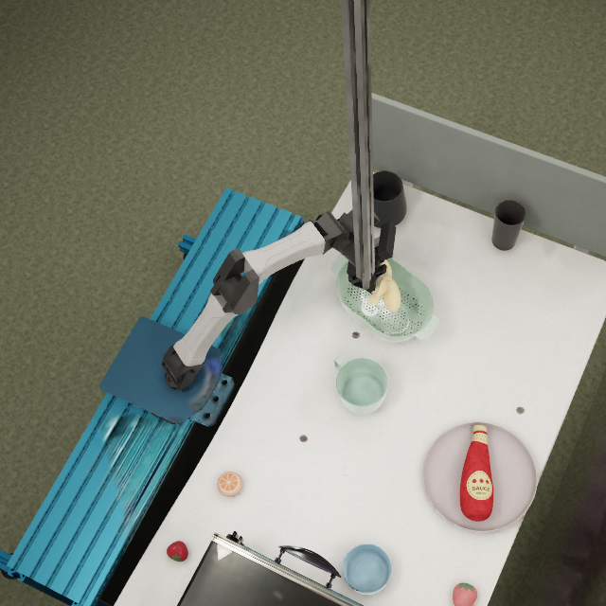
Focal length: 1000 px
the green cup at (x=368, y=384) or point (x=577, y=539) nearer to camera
The green cup at (x=368, y=384).
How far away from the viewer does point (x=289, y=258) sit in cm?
220 centimetres.
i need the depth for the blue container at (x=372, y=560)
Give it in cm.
229 centimetres.
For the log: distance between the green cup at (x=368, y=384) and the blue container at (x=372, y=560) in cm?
43 centimetres.
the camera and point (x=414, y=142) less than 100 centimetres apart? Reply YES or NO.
NO.
